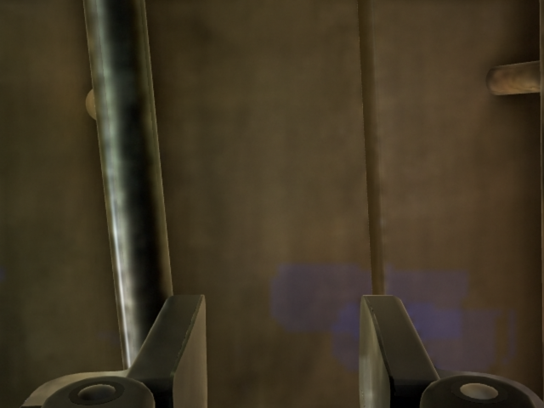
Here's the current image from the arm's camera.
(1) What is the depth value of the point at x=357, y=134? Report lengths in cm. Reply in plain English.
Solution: Relative to the camera, the point at x=357, y=134 sits at a depth of 18.3cm.
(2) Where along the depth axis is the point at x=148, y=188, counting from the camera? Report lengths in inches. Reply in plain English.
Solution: The range from the camera to the point at x=148, y=188 is 5.0in.
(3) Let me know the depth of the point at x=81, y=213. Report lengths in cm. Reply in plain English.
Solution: The distance from the camera to the point at x=81, y=213 is 15.4cm.
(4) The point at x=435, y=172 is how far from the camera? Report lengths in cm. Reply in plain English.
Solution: The z-distance from the camera to the point at x=435, y=172 is 19.5cm.
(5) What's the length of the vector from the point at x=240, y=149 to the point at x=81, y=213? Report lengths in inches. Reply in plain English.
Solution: Straight-line distance, the point at x=240, y=149 to the point at x=81, y=213: 1.8in.
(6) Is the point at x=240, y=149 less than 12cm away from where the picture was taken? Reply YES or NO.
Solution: NO
